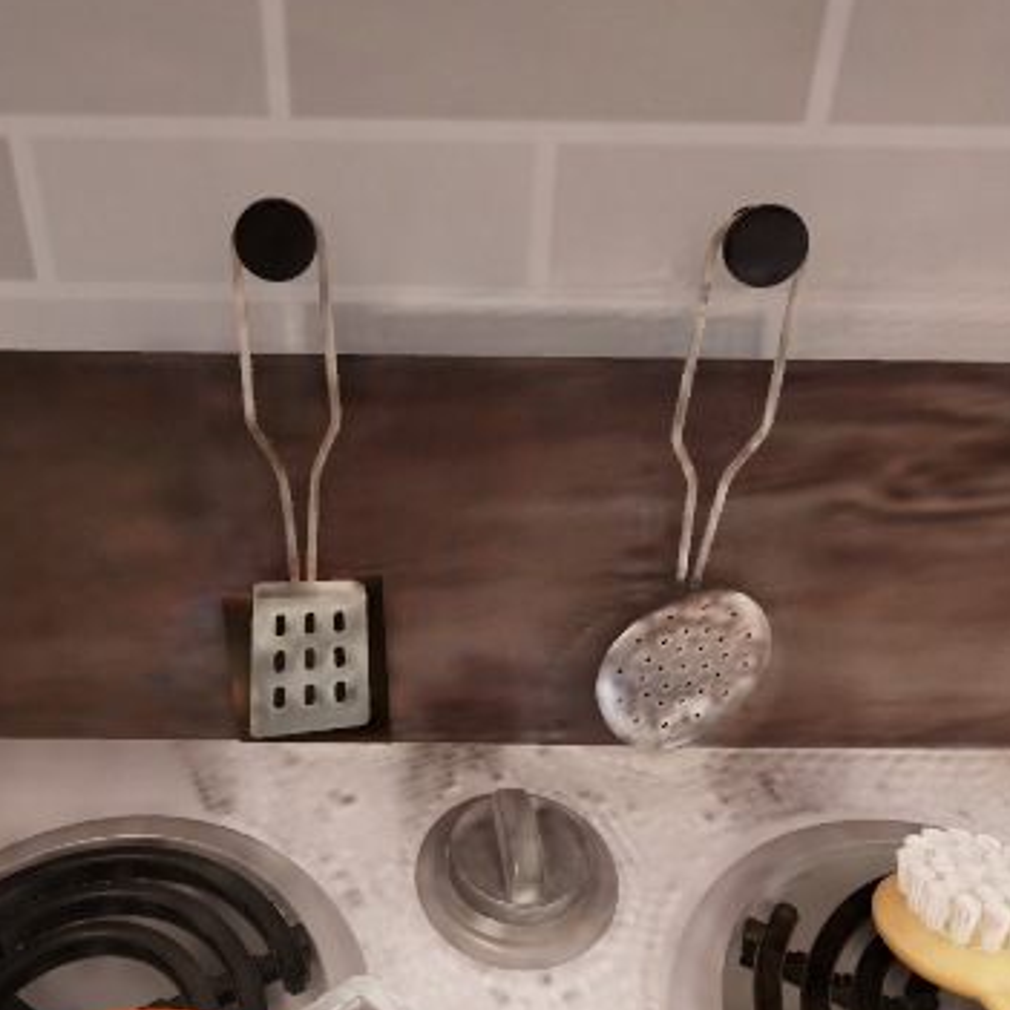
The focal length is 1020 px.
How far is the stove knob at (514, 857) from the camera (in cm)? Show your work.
Physical span: about 3.7 cm
Edge pixels: (446, 857), (587, 857)
Apparent span = 587 - 446 = 141 px
Distance = focal length * physical span / apparent span = 1020 * 3.7 / 141 = 26.8 cm
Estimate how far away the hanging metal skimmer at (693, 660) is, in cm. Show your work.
Physical span: about 5.3 cm
Edge pixels: (604, 721), (765, 613)
Apparent span = sqrt((765 - 604)^2 + (721 - 613)^2) = 194 px
Distance = focal length * physical span / apparent span = 1020 * 5.3 / 194 = 27.9 cm
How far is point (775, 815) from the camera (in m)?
0.296
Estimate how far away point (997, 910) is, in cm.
21.7
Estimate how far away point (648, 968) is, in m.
0.255
